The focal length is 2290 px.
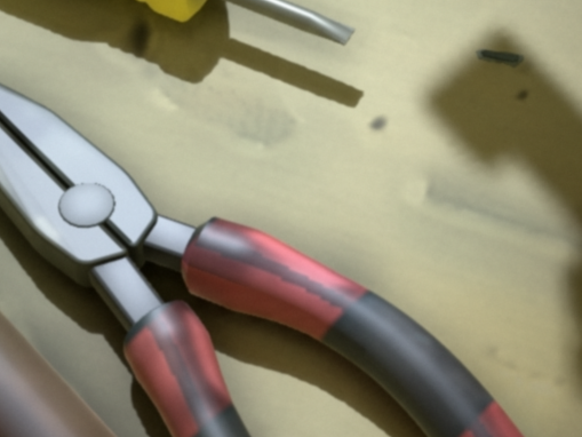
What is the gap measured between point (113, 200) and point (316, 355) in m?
0.067

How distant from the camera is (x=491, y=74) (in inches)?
25.04

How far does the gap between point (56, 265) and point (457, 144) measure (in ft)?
0.376

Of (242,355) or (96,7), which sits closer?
(242,355)

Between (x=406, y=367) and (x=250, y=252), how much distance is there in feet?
0.167

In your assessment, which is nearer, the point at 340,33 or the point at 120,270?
the point at 120,270

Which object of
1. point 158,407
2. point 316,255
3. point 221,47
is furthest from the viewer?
point 221,47

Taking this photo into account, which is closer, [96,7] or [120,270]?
[120,270]

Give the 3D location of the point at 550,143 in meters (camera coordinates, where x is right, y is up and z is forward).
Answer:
(0.070, 0.020, 0.622)

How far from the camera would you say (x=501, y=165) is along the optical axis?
0.618m

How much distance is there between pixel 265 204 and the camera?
612 mm

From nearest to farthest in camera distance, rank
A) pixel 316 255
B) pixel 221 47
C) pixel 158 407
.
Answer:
1. pixel 158 407
2. pixel 316 255
3. pixel 221 47

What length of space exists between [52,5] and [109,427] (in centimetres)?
14.1

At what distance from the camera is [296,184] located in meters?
0.616

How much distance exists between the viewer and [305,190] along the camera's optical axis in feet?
2.017

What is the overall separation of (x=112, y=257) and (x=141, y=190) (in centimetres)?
2.3

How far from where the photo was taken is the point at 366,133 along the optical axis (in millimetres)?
625

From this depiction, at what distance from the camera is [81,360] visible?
1.920ft

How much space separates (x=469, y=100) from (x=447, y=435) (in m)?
0.115

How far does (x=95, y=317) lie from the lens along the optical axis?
0.593m

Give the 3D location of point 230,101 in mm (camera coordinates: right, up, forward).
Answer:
(-17, 32, 633)

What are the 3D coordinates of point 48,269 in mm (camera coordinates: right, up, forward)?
(-64, -13, 602)

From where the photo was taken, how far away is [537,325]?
589 mm
